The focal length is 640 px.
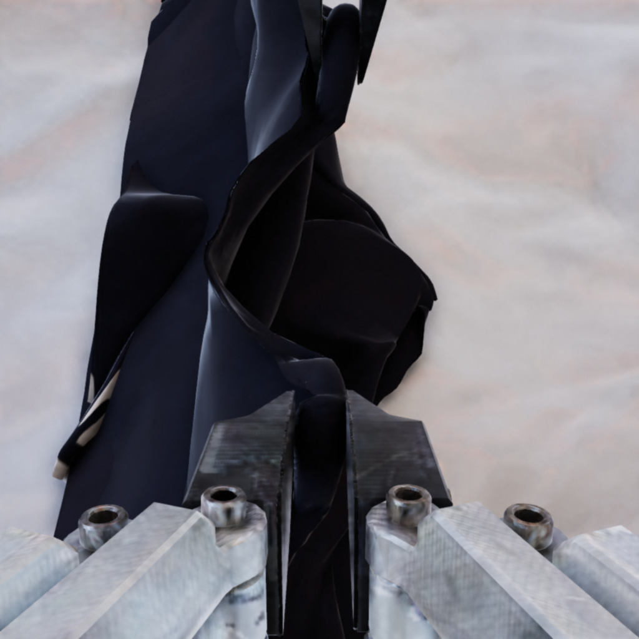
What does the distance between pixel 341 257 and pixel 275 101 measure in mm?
90

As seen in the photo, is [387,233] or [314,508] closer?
[314,508]

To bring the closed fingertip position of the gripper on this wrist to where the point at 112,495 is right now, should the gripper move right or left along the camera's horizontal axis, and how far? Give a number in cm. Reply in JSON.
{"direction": "left", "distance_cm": 7.5}

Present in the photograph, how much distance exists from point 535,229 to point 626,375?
100mm

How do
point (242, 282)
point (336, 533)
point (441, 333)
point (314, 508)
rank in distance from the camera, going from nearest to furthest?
point (314, 508)
point (242, 282)
point (336, 533)
point (441, 333)

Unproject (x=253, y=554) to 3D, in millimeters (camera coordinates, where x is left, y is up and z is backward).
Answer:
(8, -27, -73)

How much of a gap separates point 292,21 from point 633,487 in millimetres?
281

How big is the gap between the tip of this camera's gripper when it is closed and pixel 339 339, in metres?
0.14

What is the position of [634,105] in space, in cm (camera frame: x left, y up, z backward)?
(-21.7, 14.7, -44.2)

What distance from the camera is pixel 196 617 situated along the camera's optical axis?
0.07 meters

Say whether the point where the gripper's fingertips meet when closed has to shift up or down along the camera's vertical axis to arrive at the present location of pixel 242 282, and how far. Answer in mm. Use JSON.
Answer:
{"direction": "up", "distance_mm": 31}

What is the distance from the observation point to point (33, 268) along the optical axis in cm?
29.8

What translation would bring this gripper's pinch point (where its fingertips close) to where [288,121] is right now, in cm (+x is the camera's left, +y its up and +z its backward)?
(1.0, 8.2, -6.0)

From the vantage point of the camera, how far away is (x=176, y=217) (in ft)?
0.85

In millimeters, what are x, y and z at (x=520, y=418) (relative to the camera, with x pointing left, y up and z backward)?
(-103, -51, -328)

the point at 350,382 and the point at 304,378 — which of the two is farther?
the point at 350,382

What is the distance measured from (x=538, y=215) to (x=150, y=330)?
0.26 metres

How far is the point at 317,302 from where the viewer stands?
0.29 m

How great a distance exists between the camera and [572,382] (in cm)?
34.9

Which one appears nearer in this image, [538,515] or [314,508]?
[538,515]

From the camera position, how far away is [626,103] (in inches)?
17.37

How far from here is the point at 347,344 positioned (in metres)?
0.28

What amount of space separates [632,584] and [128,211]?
0.23m

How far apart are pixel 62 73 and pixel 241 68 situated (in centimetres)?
12.5

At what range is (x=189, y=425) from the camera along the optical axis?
0.22 meters

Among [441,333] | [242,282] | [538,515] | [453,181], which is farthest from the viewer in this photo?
[453,181]

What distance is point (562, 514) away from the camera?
31.9cm
